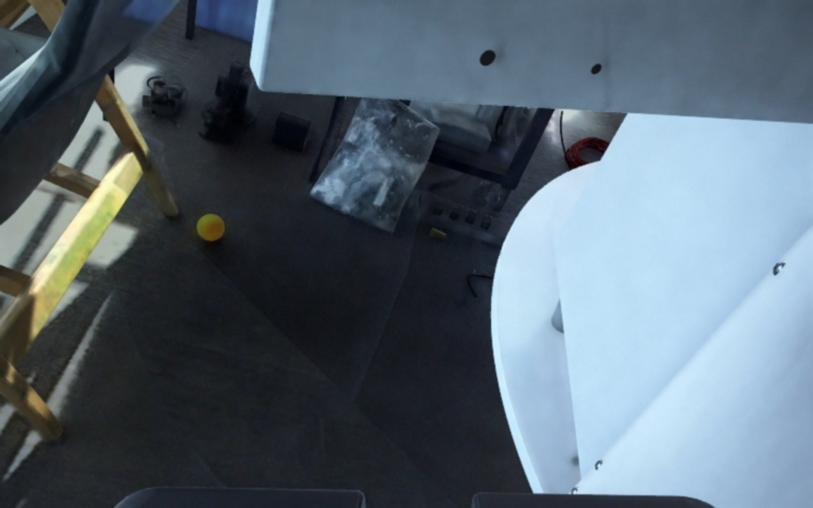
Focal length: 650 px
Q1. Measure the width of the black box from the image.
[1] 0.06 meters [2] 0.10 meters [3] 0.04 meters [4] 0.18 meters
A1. [2]

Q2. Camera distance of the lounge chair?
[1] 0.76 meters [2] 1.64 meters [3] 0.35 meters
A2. [1]

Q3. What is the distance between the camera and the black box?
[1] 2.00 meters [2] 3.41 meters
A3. [1]

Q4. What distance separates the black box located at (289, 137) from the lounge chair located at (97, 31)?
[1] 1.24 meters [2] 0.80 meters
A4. [1]

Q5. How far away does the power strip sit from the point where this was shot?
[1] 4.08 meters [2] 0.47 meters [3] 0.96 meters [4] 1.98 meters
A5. [4]

